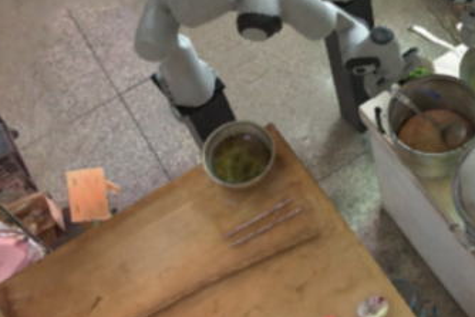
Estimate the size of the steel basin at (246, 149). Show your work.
Physical size: about 22.2 cm
Edges: (200, 154), (274, 154)
Size in pixels = 274 - 200 = 74 px
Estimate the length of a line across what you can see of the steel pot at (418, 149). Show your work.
Physical size: about 30.8 cm
Edges: (396, 154), (474, 90)
Size in pixels = sqrt((474 - 396)^2 + (154 - 90)^2) = 101 px
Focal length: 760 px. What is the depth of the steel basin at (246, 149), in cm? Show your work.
Distance from the camera = focal length * physical size / size in pixels = 760 * 22.2 / 74 = 228.0 cm
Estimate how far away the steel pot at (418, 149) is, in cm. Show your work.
Distance from the camera = focal length * physical size / size in pixels = 760 * 30.8 / 101 = 231.8 cm
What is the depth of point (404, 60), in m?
2.388
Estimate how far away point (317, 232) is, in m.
2.207
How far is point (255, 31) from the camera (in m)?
1.998
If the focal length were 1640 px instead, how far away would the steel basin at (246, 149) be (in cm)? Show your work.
Distance from the camera = focal length * physical size / size in pixels = 1640 * 22.2 / 74 = 492.0 cm
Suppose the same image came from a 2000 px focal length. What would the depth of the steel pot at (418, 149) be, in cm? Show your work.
Distance from the camera = focal length * physical size / size in pixels = 2000 * 30.8 / 101 = 609.9 cm
